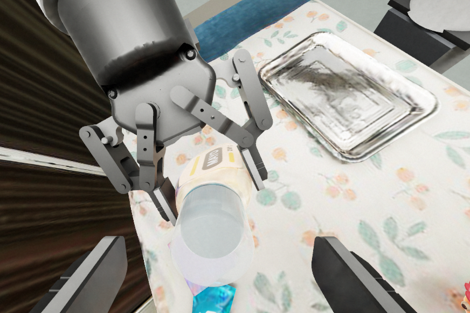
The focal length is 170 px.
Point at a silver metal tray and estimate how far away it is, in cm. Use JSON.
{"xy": [318, 78], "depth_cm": 34.3}
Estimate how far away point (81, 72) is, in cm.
60.3
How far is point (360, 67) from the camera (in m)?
0.33
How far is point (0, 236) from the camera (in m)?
0.34
